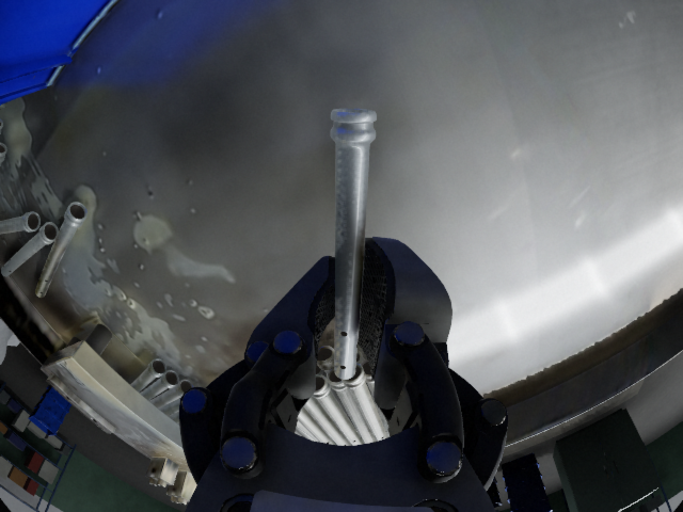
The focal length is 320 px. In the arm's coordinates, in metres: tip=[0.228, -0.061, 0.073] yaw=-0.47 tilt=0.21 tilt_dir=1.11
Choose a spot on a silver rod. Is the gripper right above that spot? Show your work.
Silver rod: pixel (26, 252)
Spot straight below the gripper: (349, 226)
Gap right in the image ≈ -0.252 m
Gap up in the image ≈ -0.012 m
Image right, in the arm's axes = (cos(yaw), sin(yaw)) = (cos(-0.47), sin(-0.47)) = (0.892, -0.453)
Image up, in the arm's axes = (-sin(yaw), cos(yaw)) = (0.453, 0.892)
Move = gap right × image right + gap up × image up = -0.252 × (0.892, -0.453) + (-0.012) × (0.453, 0.892) = (-0.230, 0.103) m
New position = tip + move = (0.228, -0.061) + (-0.230, 0.103) = (-0.002, 0.042) m
Distance to move = √((-0.230)² + 0.103²) = 0.252 m
Lined up (within 0.02 m)? 0.252 ≥ 0.02, so no
